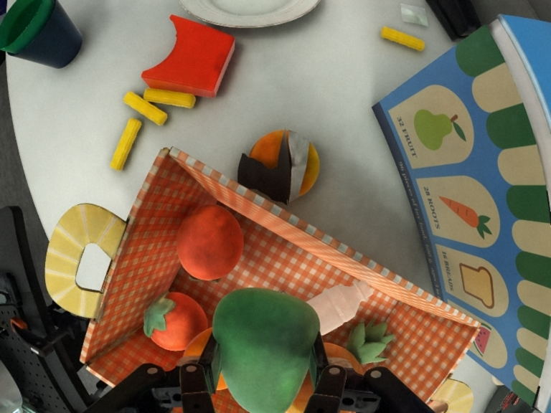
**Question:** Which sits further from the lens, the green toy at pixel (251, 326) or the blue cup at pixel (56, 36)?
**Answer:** blue cup

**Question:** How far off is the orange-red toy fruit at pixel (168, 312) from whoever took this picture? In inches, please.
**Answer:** 7.1

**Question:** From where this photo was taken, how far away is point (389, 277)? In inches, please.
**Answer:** 5.7

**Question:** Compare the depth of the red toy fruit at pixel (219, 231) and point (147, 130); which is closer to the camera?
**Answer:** red toy fruit at pixel (219, 231)

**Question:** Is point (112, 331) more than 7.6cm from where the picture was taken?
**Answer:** Yes

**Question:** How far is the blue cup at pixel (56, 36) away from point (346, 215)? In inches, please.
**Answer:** 14.1

